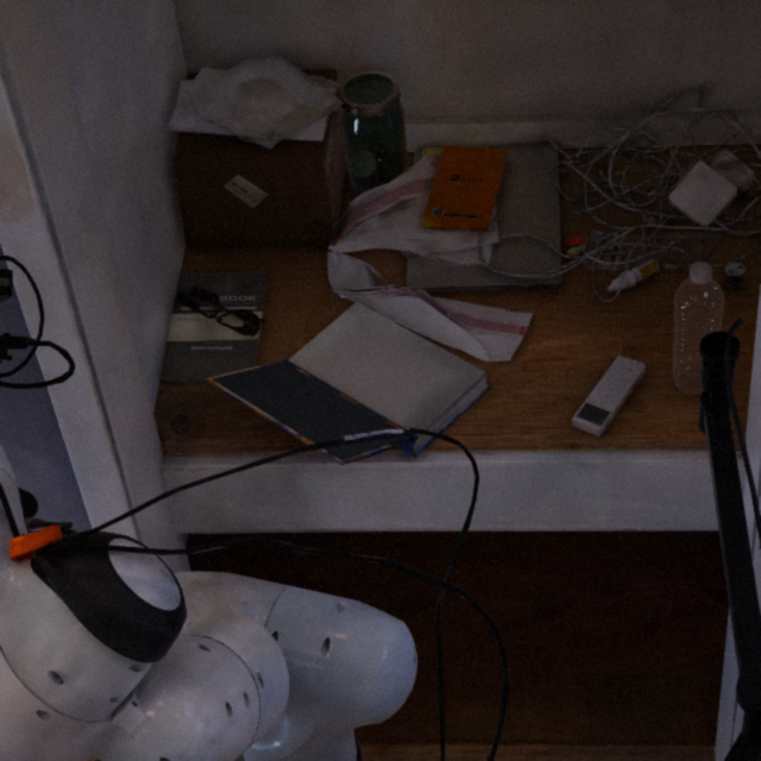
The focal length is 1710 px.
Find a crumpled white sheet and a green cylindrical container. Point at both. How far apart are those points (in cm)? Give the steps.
Crumpled white sheet: pixel (479, 326), depth ~ 232.3 cm
Green cylindrical container: pixel (363, 120), depth ~ 245.5 cm
Difference across the image ~ 33.9 cm
Depth difference = 245.5 - 232.3 = 13.2 cm
Total distance = sqrt(difference across the image**2 + depth difference**2) = sqrt(33.9**2 + 13.2**2) = 36.4 cm
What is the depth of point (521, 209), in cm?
248.1
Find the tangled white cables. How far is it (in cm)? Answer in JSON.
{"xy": [605, 151], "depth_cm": 250.2}
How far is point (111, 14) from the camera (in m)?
2.110
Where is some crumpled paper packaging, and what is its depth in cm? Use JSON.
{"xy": [310, 100], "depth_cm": 243.5}
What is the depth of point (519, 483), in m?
2.211
